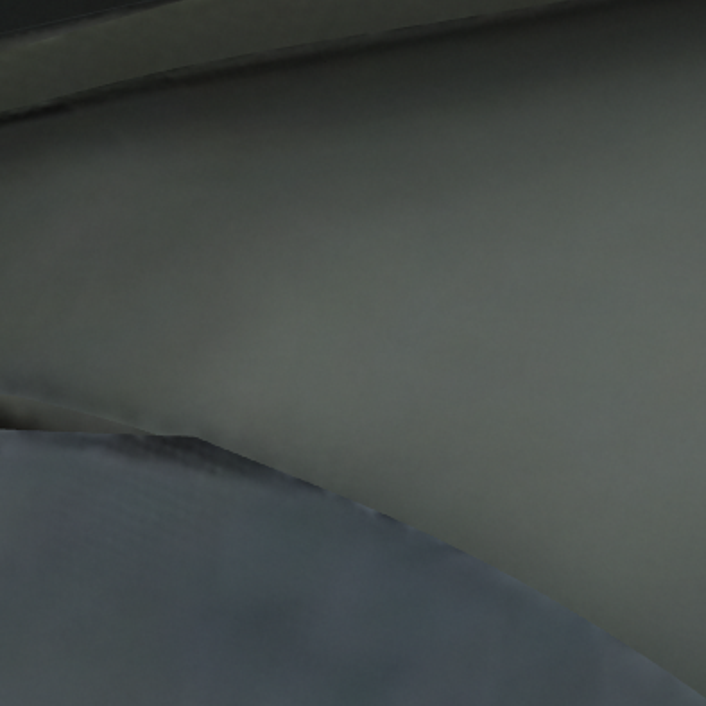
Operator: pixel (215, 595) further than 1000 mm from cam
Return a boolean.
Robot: False
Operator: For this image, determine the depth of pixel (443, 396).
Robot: Roughly 638 mm.
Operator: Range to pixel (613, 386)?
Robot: Roughly 642 mm.
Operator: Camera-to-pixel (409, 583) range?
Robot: Roughly 580 mm.
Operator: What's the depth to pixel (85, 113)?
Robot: Roughly 662 mm.
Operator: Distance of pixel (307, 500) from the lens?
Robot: Roughly 588 mm.
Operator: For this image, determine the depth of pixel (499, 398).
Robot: Roughly 639 mm.
